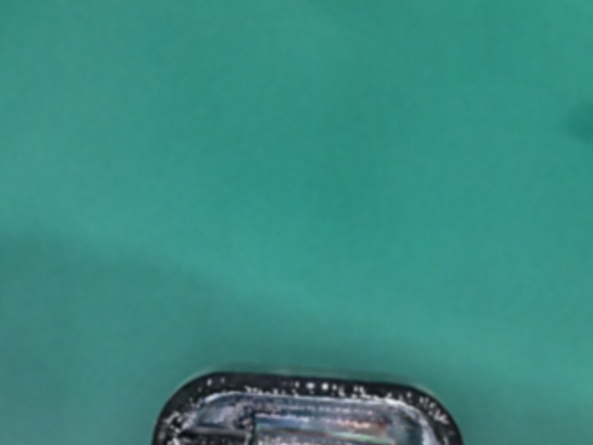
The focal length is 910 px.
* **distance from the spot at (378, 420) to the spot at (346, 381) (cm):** 1
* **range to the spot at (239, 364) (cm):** 12
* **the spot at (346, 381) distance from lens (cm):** 11
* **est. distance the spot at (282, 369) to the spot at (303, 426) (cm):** 1
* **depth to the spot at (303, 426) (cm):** 12
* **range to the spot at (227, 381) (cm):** 11
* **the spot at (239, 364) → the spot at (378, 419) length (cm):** 2
